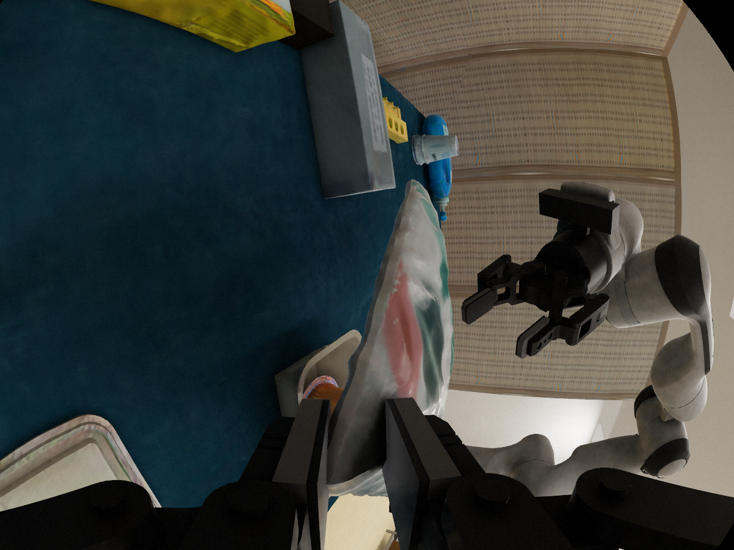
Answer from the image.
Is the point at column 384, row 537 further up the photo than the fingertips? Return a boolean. false
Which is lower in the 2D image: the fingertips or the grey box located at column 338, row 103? the fingertips
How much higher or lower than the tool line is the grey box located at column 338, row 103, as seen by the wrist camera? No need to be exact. 9 inches up
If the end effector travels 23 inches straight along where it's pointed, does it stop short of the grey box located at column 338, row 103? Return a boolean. false
